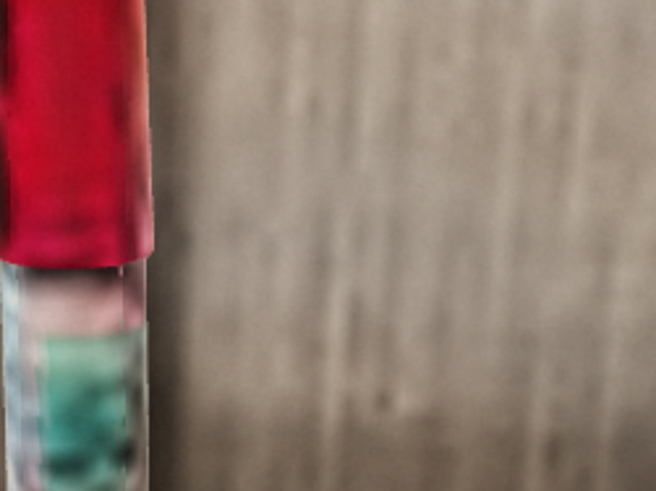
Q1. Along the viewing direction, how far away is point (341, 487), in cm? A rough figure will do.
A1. 20

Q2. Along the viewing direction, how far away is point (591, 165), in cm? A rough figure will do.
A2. 19

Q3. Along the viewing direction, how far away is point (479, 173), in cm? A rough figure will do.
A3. 19

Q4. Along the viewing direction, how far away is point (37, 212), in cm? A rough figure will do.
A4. 17

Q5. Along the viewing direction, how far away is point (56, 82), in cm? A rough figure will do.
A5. 17

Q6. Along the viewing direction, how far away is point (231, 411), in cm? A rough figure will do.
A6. 20

